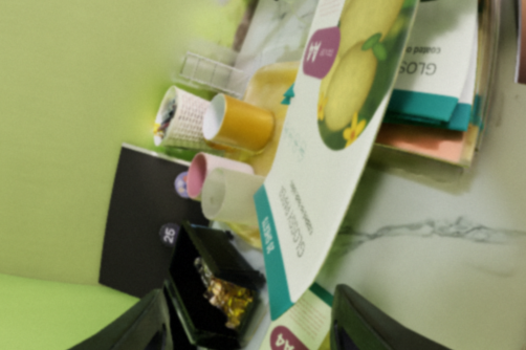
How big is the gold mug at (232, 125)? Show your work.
Physical span ≈ 12.7 cm
Endpoints: (204, 116), (270, 138)
Span in the image = √((270 − 204)² + (138 − 116)²) = 70 px
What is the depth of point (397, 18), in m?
0.137
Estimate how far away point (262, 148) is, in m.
0.517
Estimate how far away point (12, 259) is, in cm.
53.7
